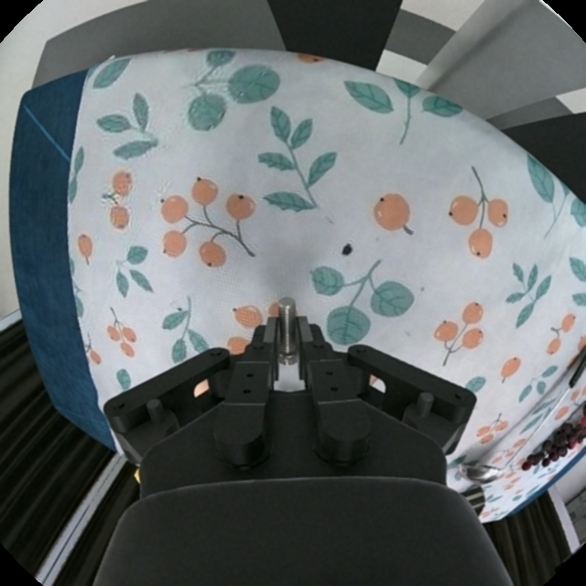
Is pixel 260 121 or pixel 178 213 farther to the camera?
pixel 178 213

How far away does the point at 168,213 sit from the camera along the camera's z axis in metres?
0.179

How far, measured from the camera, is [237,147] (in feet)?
0.512

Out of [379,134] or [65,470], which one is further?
[65,470]

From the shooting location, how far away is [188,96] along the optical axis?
5.73 inches

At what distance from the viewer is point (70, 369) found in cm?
29.1

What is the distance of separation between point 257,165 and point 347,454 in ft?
0.542

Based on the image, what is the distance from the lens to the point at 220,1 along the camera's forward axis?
0.521 m

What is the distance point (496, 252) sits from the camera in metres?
0.156

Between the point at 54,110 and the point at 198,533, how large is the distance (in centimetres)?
35.8

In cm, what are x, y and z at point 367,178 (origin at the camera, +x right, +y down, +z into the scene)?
(4.7, -7.3, 15.4)

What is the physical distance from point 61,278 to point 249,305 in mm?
240

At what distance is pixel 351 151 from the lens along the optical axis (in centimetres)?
14.8

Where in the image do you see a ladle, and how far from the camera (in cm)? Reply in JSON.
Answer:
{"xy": [469, 470], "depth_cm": 22.1}

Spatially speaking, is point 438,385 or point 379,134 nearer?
point 438,385

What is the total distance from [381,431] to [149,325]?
0.225 meters

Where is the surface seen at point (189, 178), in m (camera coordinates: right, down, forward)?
(-0.074, -0.082, 0.168)

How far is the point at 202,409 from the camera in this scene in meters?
0.099
